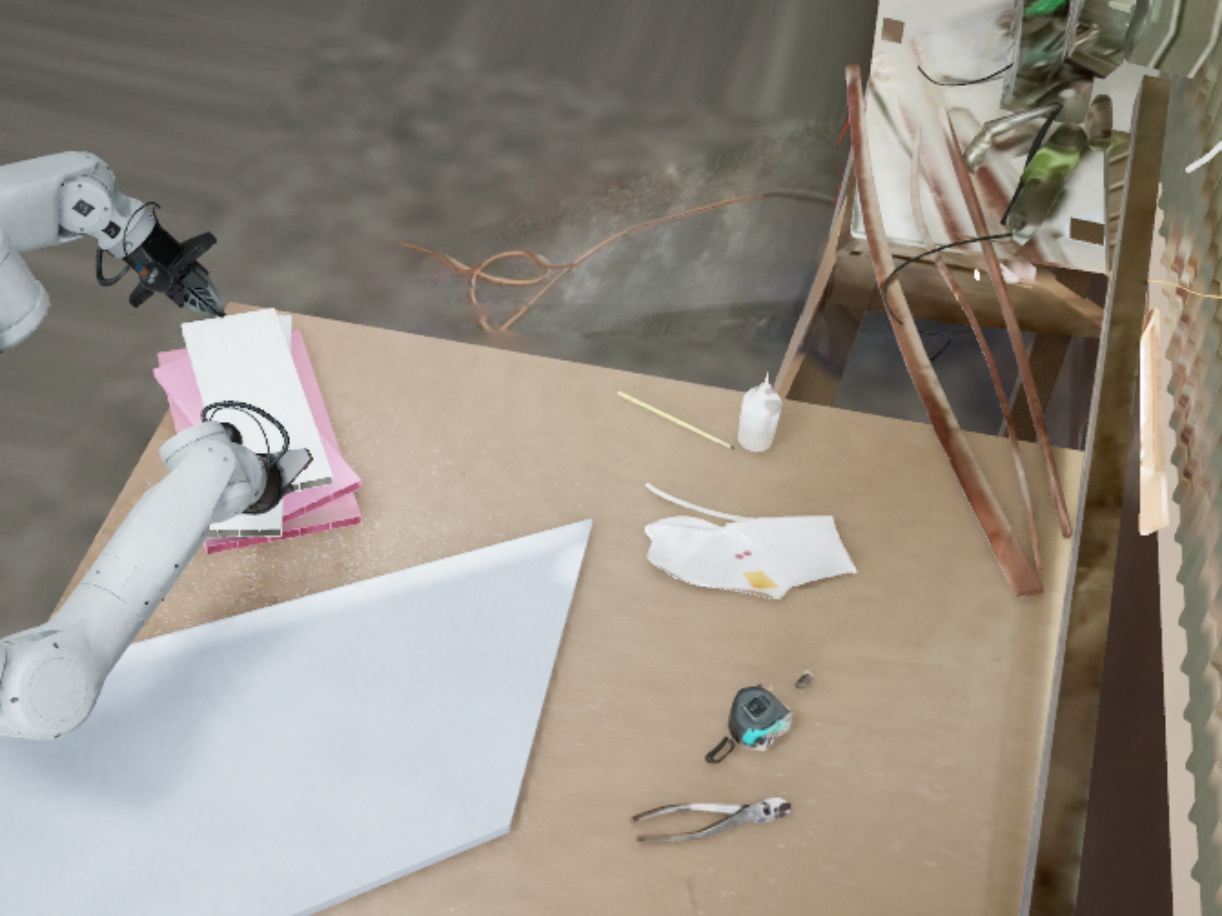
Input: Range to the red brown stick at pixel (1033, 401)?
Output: Close to 2.70 m.
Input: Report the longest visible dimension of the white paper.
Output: Roughly 0.27 m.
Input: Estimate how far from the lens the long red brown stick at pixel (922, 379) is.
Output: 2.71 m from the camera.
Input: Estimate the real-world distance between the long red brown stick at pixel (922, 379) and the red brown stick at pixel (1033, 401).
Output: That's roughly 0.17 m.
